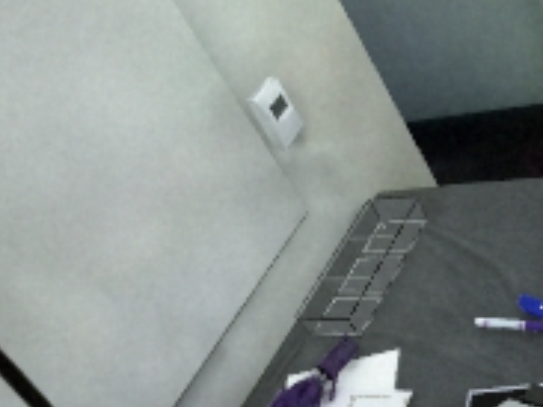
The camera is separated from the point at (x=158, y=34) by 152 centimeters.
The depth at the point at (x=72, y=292) is 138 centimeters.
Along the camera's viewing axis, the point at (x=96, y=75) is 143 centimeters out.
In this image, the depth of the clear divided tray seen at (x=339, y=301) is roughly 171 centimeters.
Depth comparison of the point at (x=1, y=218) and the point at (x=345, y=161): the farther is the point at (x=345, y=161).
The vector from the clear divided tray seen at (x=339, y=301) to the point at (x=1, y=218) has a length of 68 centimeters.
The camera sees the point at (x=212, y=357) at a depth of 157 centimeters.
